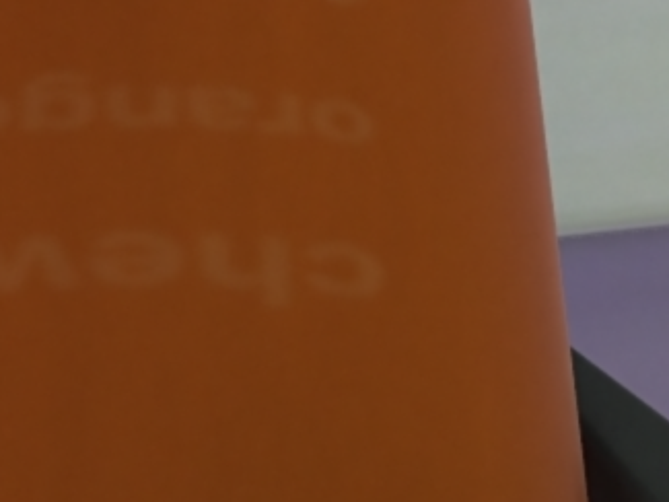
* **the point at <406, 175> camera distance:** 8.6 centimeters
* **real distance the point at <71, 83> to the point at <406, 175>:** 1.8 centimeters
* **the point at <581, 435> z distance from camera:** 9.9 centimeters
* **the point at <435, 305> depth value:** 8.4 centimeters
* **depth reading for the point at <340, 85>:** 8.5 centimeters
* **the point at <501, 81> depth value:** 9.5 centimeters
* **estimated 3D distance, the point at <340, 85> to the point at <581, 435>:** 2.8 centimeters
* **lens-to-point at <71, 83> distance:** 8.1 centimeters
